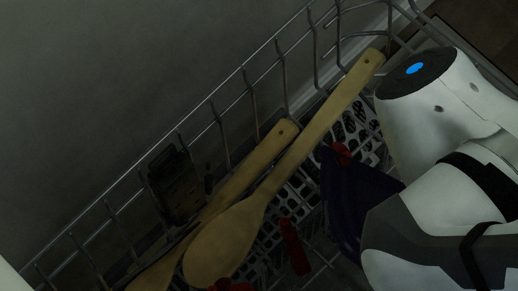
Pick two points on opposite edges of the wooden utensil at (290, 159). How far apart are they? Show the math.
Physical span ≈ 30.6 cm
Opposite edges: (190, 286), (378, 50)
Apparent span = √((378 − 190)² + (286 − 50)²) = 302 px
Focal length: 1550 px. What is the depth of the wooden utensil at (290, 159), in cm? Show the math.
Distance = focal length × physical span ÷ apparent span = 1550 × 30.6 ÷ 302 = 157.1 cm
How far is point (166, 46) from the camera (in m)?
1.545
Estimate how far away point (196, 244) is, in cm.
148.6
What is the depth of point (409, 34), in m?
2.138
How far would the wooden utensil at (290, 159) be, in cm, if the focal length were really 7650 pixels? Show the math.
Distance = focal length × physical span ÷ apparent span = 7650 × 30.6 ÷ 302 = 775.1 cm
